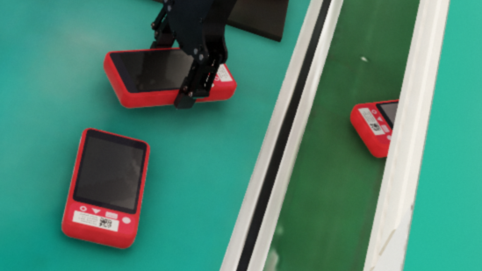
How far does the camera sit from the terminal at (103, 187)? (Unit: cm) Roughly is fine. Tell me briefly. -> The terminal at (103, 187) lies at roughly 106 centimeters from the camera.
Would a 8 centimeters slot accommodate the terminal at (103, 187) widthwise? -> Yes
